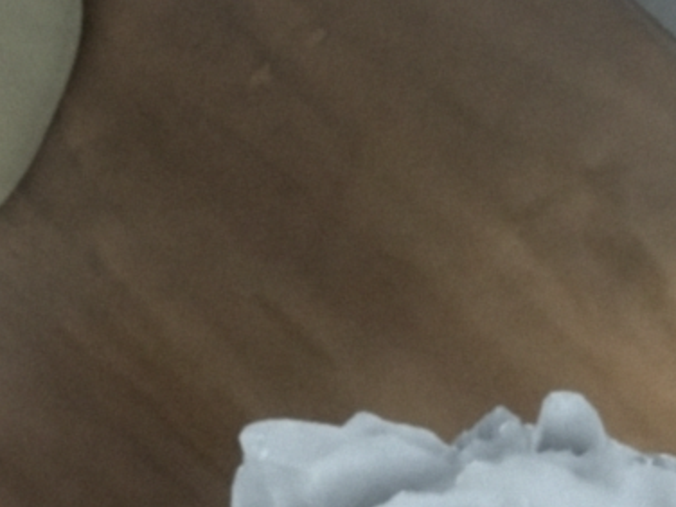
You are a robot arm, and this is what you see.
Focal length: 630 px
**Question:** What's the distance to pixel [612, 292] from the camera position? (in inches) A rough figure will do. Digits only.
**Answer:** 8

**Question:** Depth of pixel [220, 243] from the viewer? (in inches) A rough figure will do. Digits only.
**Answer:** 10

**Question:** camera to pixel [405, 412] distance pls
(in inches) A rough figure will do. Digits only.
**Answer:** 9

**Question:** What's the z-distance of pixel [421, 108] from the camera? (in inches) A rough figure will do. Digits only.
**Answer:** 9

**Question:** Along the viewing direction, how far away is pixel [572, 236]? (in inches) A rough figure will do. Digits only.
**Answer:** 9

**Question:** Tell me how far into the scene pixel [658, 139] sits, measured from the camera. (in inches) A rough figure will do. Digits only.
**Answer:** 8

